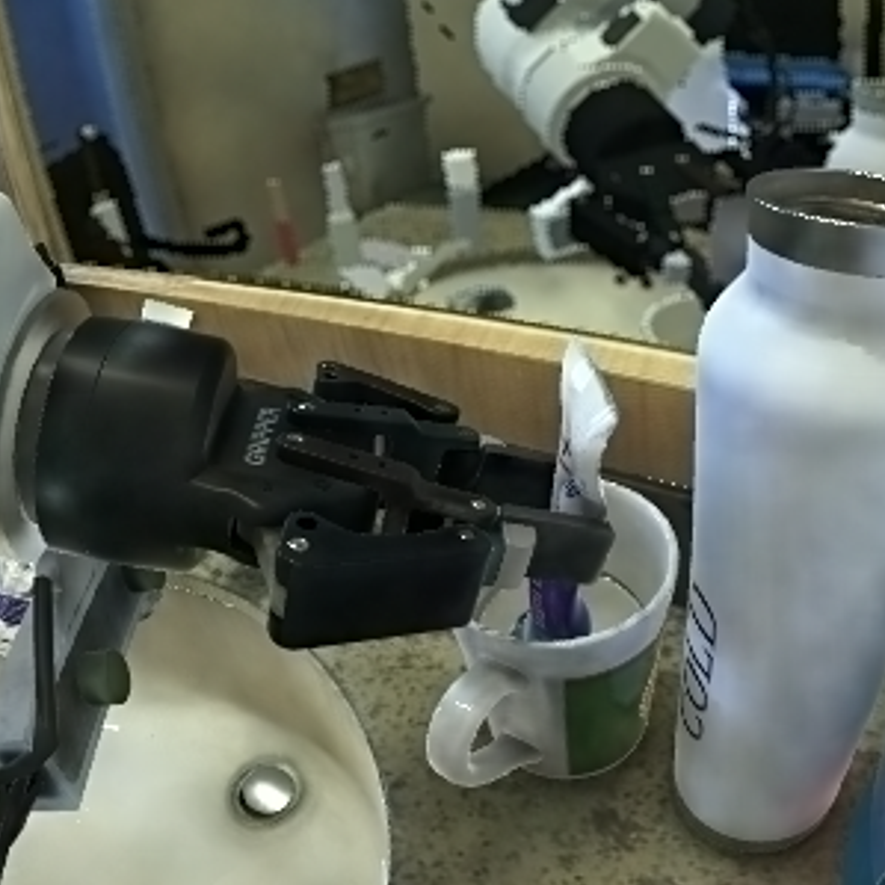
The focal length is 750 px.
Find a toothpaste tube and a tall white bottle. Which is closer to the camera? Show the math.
Toothpaste tube: at (581, 418), depth ≈ 21.9 cm
Tall white bottle: at (788, 516), depth ≈ 17.0 cm
Depths: 17.0 < 21.9
Closer: tall white bottle
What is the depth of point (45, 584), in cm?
15.8
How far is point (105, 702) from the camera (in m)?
0.211
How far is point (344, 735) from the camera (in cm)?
44.2
